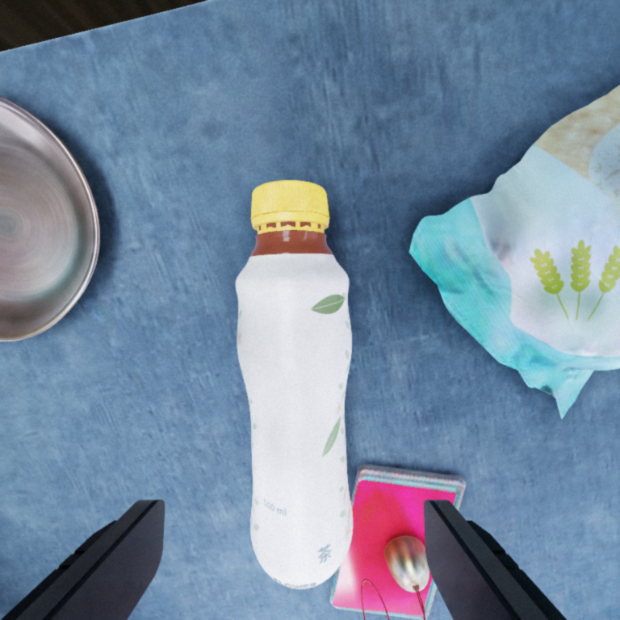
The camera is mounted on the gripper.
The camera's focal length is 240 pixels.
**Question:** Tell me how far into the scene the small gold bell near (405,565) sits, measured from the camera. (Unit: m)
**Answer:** Approximately 0.167 m.

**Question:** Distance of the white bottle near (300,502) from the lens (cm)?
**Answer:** Approximately 11.9 cm.

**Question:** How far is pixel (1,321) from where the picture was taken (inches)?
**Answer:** Approximately 6.2 in.

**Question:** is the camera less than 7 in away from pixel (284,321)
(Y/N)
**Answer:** Y.

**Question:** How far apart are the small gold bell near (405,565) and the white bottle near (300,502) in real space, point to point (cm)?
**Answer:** Approximately 11.7 cm.

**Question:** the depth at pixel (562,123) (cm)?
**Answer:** Approximately 12.9 cm.

